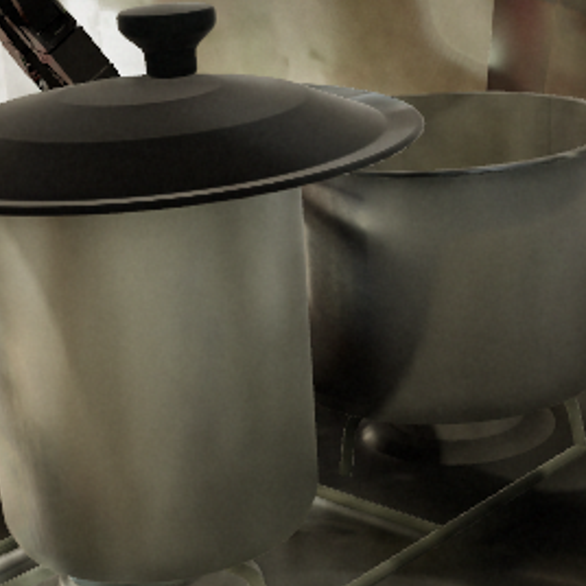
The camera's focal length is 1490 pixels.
Prompt: camera to the dark lid @ (79, 132) longer than camera to pixel (453, 38)? Answer yes or no.
Response: no

Prompt: What's the distance between pixel (381, 108) and the dark lid @ (79, 132)?
Response: Estimated: 5.2 inches.

Prompt: For this photo, is pixel (119, 180) or pixel (344, 224) closer to the camera?
Response: Pixel (119, 180) is nearer.

Prompt: How far away does pixel (127, 510) sit from the point where this was shot?
Response: It's about 21.8 inches away.

Prompt: how far is it pixel (453, 38) to pixel (127, 510)
Response: Looks like 22.6 inches.

Prompt: In this picture, how far from the camera is pixel (66, 473)?
Response: Roughly 21.9 inches from the viewpoint.

Prompt: So how far away from us is pixel (381, 108) in this picture?
Response: Somewhere near 23.1 inches.

Prompt: I'd like the distance from the camera to pixel (151, 462).
Response: I'd estimate 21.6 inches.

